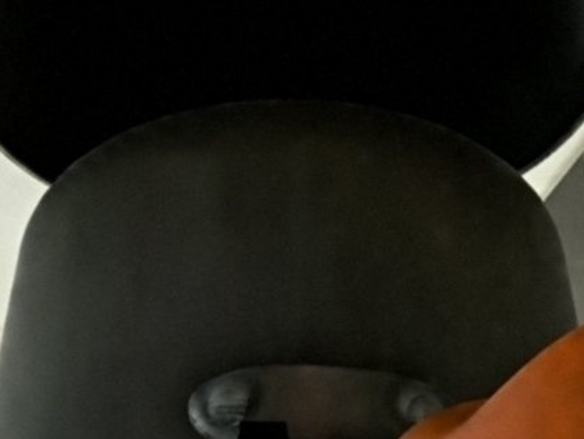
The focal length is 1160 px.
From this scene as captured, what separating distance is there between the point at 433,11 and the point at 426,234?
201mm

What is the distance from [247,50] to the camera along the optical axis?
45.6 cm

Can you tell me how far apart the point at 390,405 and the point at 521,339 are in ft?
0.144

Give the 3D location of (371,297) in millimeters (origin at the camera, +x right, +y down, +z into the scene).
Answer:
(16, 16, 242)

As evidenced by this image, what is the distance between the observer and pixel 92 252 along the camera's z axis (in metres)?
0.261

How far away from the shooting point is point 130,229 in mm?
258

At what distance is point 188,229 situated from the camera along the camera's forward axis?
0.827ft

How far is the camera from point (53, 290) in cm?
26.5

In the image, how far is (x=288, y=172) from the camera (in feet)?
0.842

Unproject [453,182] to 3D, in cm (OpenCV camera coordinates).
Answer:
(3.6, -0.8, 26.7)

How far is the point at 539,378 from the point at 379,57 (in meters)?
0.401

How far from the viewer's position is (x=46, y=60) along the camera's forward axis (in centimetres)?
39.8

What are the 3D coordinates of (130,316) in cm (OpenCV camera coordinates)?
(-3.4, 2.1, 24.5)

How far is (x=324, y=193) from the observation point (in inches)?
10.01

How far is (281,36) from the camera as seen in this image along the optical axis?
1.508 feet
